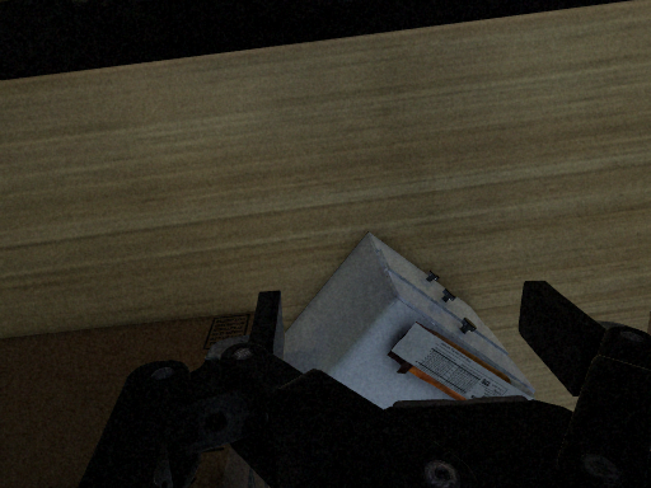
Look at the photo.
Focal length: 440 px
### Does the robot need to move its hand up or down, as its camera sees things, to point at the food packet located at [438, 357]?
Camera frame says down.

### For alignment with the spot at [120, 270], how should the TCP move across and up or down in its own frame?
Move 0.244m left and 0.115m down.

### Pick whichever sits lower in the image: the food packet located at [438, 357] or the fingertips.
The food packet located at [438, 357] is lower in the image.

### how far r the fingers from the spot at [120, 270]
Looks like 0.415m.

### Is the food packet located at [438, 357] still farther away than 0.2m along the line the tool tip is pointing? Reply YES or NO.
NO

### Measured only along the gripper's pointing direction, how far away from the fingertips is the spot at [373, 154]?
It's 0.317m.

